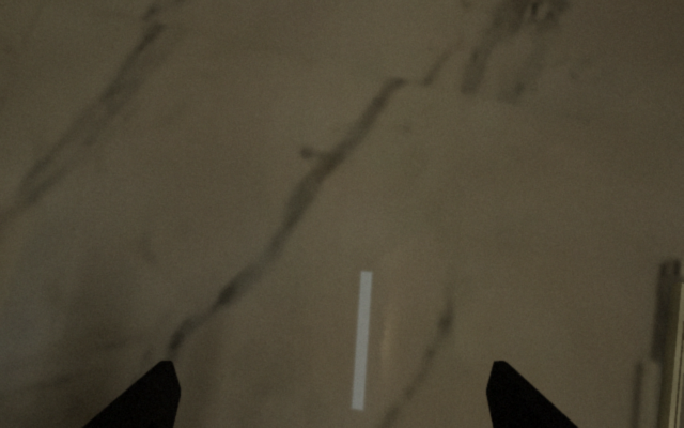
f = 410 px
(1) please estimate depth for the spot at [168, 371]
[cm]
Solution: 11.1
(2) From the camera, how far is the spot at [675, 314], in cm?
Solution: 58.4
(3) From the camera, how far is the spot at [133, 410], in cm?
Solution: 9.3
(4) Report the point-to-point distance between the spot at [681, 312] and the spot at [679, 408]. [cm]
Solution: 12.7
